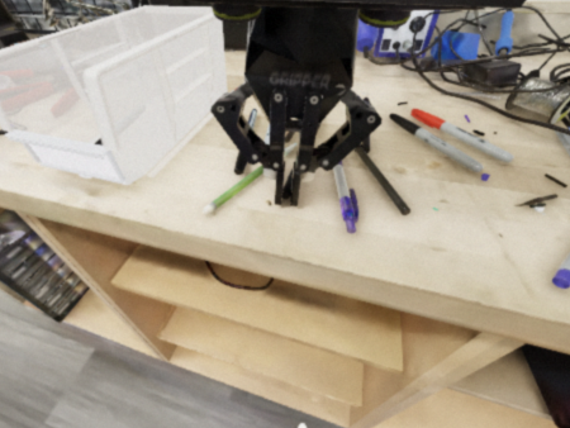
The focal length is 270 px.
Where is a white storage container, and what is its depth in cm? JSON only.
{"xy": [138, 90], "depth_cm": 26.6}
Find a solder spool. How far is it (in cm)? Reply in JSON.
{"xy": [544, 105], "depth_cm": 34.3}
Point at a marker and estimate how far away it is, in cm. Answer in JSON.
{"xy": [564, 279], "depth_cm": 18.9}
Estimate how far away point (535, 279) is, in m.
0.20
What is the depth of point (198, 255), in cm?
26.4
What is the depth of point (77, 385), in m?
0.96
